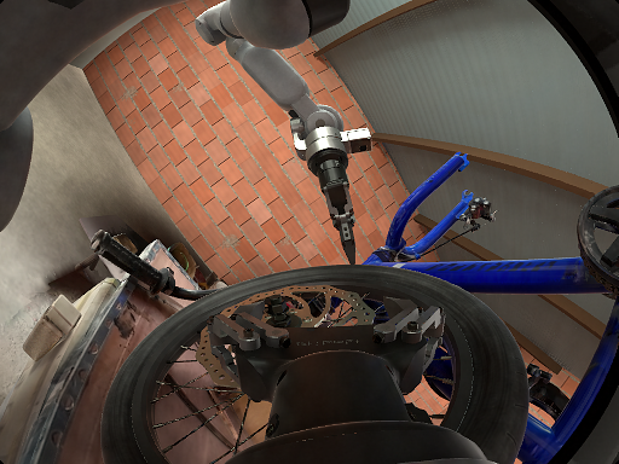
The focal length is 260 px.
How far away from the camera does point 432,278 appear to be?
0.29 m

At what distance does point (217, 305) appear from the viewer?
1.114ft

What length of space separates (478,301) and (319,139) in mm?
357

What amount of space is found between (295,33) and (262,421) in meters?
0.53

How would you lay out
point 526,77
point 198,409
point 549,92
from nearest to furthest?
point 198,409
point 549,92
point 526,77

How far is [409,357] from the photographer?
0.10 metres

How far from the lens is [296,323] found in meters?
0.21

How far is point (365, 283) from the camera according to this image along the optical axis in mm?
335

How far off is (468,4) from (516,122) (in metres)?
0.87

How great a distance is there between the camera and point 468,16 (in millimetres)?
1076

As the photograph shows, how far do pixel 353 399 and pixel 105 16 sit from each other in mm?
199

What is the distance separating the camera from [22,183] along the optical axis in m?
0.13

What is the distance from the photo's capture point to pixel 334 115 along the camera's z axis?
0.48 metres

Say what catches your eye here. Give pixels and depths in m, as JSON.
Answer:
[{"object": "black tire", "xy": [504, 370], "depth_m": 0.130}]

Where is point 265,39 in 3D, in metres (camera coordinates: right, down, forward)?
(-0.052, -0.225, 0.250)

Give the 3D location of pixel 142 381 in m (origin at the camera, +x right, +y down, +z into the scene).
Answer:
(-0.162, 0.145, 0.192)

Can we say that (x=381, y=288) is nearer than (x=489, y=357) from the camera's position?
No

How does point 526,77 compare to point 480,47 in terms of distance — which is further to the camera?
point 480,47
